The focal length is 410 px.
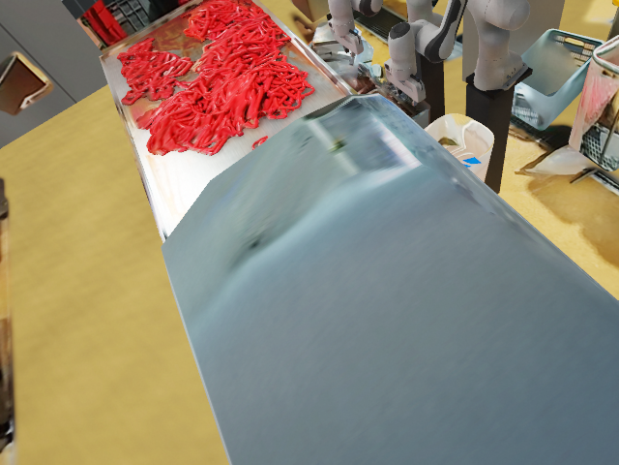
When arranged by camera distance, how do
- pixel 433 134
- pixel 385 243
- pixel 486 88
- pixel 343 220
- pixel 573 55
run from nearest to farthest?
pixel 385 243 → pixel 343 220 → pixel 486 88 → pixel 433 134 → pixel 573 55

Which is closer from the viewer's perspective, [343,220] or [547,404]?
[547,404]

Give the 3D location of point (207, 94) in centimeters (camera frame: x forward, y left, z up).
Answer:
(232.2, 57.2, 77.3)

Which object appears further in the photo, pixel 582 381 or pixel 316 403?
pixel 316 403

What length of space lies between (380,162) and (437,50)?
0.58 meters

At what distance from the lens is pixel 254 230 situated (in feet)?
3.45

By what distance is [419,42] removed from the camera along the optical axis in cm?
140.6

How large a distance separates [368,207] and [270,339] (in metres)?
0.37

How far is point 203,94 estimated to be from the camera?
2.32 m

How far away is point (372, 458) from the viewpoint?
715mm

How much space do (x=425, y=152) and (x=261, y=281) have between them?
0.52 meters

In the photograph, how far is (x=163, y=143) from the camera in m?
2.21

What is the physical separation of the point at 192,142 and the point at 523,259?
5.846ft

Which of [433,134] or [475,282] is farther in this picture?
[433,134]

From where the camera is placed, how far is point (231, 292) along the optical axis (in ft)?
3.38

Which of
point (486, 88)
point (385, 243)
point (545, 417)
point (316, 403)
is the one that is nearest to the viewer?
point (545, 417)

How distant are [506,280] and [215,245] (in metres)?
0.71

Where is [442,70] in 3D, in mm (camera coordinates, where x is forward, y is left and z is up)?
(2174, -698, 851)

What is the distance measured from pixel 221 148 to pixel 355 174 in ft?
4.07

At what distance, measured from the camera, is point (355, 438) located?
29.12 inches

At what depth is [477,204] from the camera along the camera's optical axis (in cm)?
93.0

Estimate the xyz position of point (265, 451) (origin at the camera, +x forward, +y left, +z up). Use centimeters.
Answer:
(85.1, 9.0, -45.0)

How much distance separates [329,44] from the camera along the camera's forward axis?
231.4 centimetres
